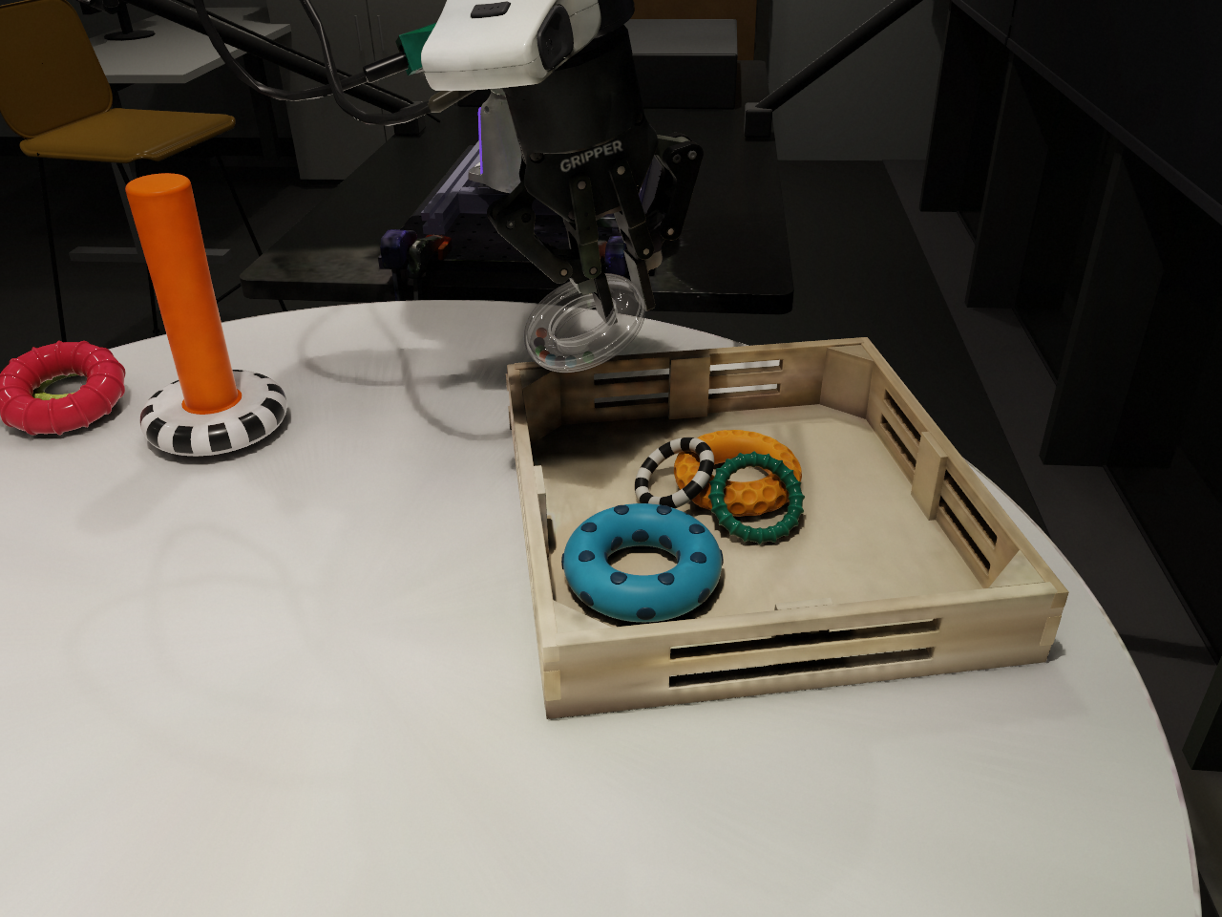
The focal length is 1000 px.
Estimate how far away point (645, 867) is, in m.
0.454
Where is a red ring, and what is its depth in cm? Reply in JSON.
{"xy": [59, 360], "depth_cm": 79.1}
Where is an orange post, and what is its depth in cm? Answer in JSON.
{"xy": [190, 319], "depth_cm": 69.9}
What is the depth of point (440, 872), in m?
0.452
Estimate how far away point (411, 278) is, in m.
1.025
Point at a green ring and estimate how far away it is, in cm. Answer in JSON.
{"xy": [723, 473], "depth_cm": 65.1}
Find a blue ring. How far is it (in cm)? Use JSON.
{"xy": [591, 550], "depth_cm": 59.6}
